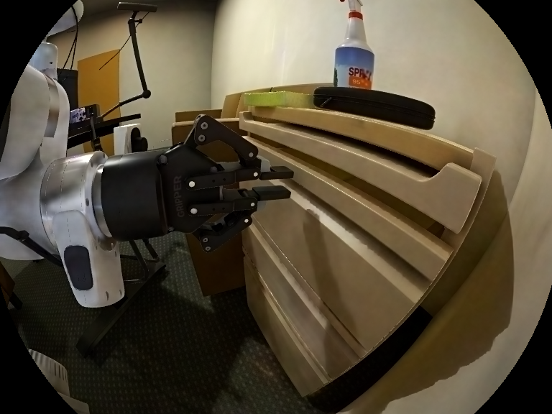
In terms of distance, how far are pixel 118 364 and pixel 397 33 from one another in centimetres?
159.3

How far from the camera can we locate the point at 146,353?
1.544ft

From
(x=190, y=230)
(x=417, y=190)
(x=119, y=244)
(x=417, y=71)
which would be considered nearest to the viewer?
(x=417, y=190)

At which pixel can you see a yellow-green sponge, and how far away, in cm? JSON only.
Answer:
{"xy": [282, 101], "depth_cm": 25.2}

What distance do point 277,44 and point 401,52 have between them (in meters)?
0.983

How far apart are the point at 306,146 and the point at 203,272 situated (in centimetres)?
56.6

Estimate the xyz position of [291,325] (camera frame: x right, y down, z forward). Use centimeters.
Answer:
(2.9, 22.1, 32.4)

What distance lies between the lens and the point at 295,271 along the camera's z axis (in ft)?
0.882

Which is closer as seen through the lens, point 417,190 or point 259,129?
point 417,190

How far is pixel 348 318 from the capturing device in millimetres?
179

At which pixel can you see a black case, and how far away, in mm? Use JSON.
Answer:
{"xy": [411, 113], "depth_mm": 172}

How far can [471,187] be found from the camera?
68mm

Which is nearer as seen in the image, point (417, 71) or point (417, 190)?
point (417, 190)

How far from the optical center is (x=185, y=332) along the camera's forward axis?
590 millimetres

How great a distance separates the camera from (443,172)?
83 millimetres

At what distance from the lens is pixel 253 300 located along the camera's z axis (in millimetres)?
556

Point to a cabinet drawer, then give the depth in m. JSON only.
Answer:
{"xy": [291, 354], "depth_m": 0.363}

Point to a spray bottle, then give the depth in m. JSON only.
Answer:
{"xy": [353, 47], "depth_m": 0.274}

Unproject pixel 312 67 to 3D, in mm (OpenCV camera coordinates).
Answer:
(200, -765, 888)

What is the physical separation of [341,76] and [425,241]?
14.02 inches

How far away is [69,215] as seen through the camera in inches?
3.15
